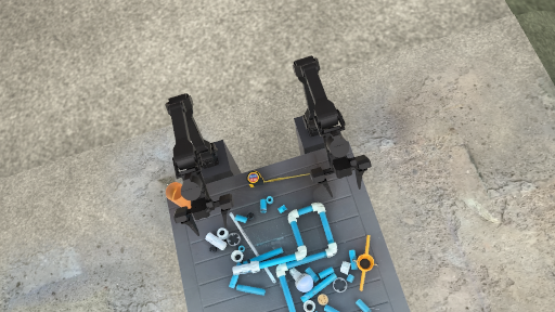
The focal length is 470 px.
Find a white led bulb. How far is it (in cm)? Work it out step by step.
Pixel: (305, 282)
Endpoints: (298, 271), (308, 291)
Apparent size = sqrt((308 - 298)^2 + (291 - 271)^2) = 22 px
Physical size ≈ 7.6 cm
Depth = focal length * physical size / apparent size = 470 * 7.6 / 22 = 162.4 cm
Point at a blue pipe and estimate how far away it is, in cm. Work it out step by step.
Pixel: (261, 293)
Endpoints: (236, 287), (265, 292)
Apparent size = sqrt((265 - 236)^2 + (292 - 287)^2) = 29 px
Physical size ≈ 10.5 cm
Depth = focal length * physical size / apparent size = 470 * 10.5 / 29 = 170.2 cm
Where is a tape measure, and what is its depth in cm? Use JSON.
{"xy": [253, 179], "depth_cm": 180.8}
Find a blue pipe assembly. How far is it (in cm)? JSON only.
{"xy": [256, 268], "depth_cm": 166.2}
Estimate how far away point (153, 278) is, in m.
2.511
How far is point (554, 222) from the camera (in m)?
2.316
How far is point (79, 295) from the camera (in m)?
2.532
